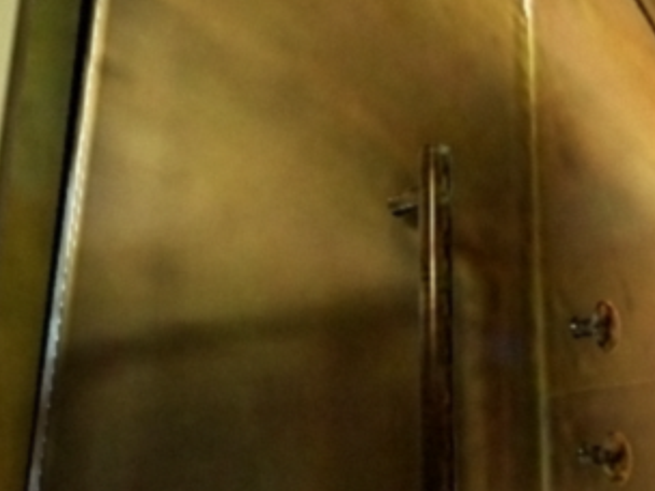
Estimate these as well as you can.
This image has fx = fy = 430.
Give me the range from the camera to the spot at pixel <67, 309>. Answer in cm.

~11.2 cm

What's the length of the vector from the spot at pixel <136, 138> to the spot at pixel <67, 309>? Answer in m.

~0.045 m

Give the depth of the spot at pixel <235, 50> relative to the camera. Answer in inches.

~5.9 in

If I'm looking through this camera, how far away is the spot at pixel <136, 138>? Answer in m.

~0.128 m

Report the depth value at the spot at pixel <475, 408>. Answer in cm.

~17.7 cm

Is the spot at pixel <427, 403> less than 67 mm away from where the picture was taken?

no

